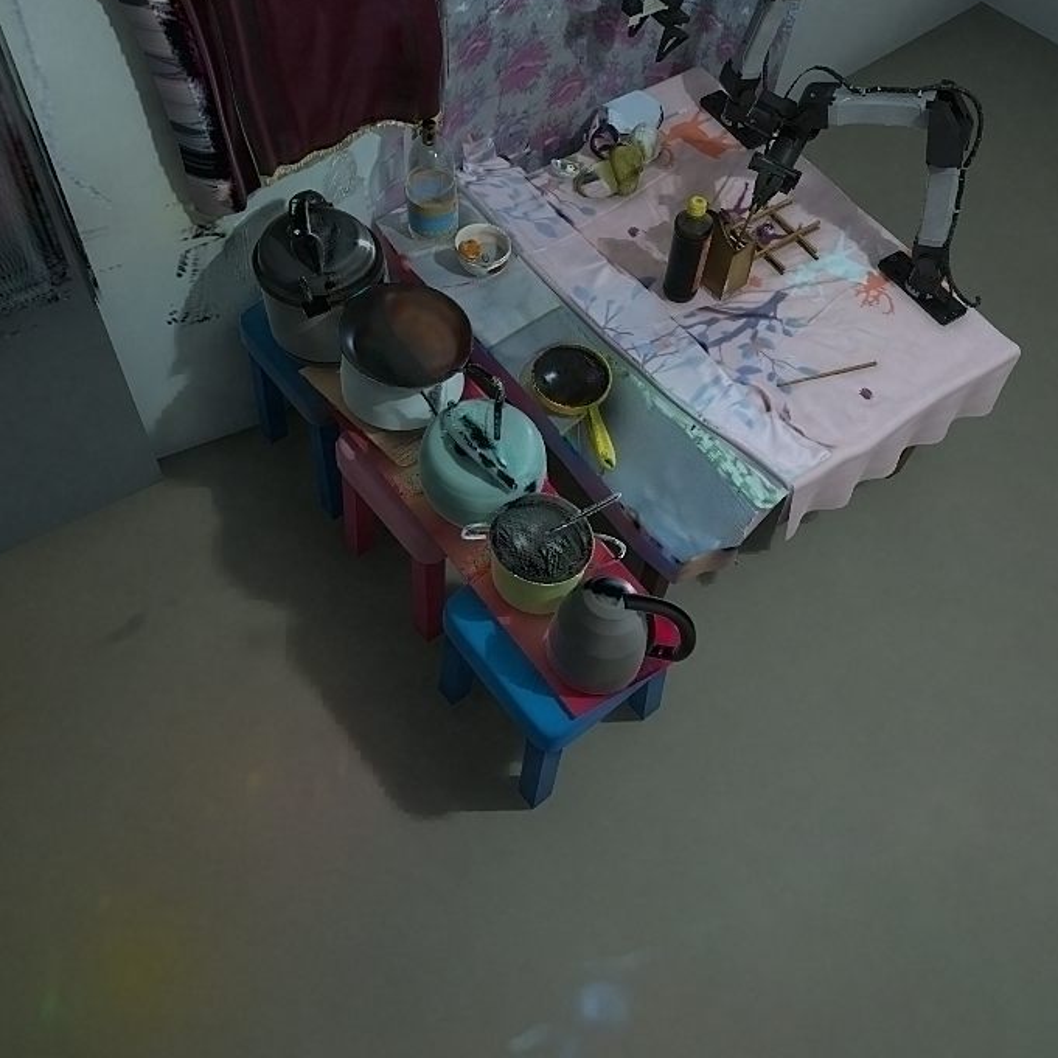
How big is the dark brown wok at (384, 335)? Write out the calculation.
Real size ≈ 25.4 cm
Opposite edges: (335, 335), (473, 335)
Size in pixels = 473 − 335 = 138 px
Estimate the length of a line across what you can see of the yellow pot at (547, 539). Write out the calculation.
Real size ≈ 26.0 cm
Opposite edges: (494, 580), (621, 495)
Size in pixels = √((621 − 494)² + (580 − 495)²) = 153 px
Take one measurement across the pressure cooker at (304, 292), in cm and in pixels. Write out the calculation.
Real size ≈ 29.6 cm
Opposite edges: (276, 343), (350, 214)
Size in pixels = √((350 − 276)² + (343 − 214)²) = 149 px
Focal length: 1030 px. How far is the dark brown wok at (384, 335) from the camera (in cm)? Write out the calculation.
Distance = focal length × real size / size in pixels = 1030 × 25.4 / 138 = 189.6 cm
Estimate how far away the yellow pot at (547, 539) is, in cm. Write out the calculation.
Distance = focal length × real size / size in pixels = 1030 × 26.0 / 153 = 175.0 cm
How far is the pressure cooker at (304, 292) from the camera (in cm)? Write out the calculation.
Distance = focal length × real size / size in pixels = 1030 × 29.6 / 149 = 204.6 cm
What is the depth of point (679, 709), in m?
2.195
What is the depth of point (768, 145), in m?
2.135
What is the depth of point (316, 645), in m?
2.247
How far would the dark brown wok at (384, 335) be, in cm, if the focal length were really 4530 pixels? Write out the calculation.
Distance = focal length × real size / size in pixels = 4530 × 25.4 / 138 = 833.8 cm
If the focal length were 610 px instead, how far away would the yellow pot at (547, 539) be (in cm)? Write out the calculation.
Distance = focal length × real size / size in pixels = 610 × 26.0 / 153 = 103.7 cm
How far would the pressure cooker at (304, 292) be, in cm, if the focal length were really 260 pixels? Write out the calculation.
Distance = focal length × real size / size in pixels = 260 × 29.6 / 149 = 51.7 cm
